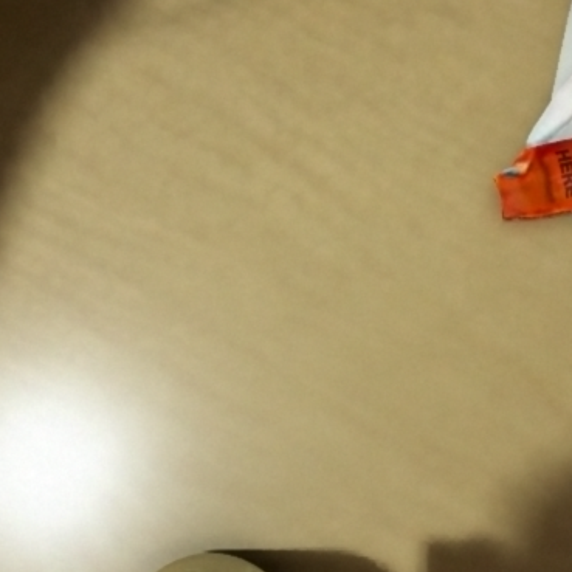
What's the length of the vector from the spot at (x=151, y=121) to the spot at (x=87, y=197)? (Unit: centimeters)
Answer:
3.8 centimeters.
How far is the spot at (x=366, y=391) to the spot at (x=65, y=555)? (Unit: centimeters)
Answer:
11.3 centimeters.
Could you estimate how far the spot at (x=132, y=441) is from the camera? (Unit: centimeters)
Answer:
22.2 centimeters.
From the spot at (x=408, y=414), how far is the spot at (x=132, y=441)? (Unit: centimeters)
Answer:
9.4 centimeters.
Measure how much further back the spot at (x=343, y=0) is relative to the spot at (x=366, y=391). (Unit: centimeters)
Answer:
3.8 centimeters.
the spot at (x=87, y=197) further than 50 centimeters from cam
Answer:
Nope.
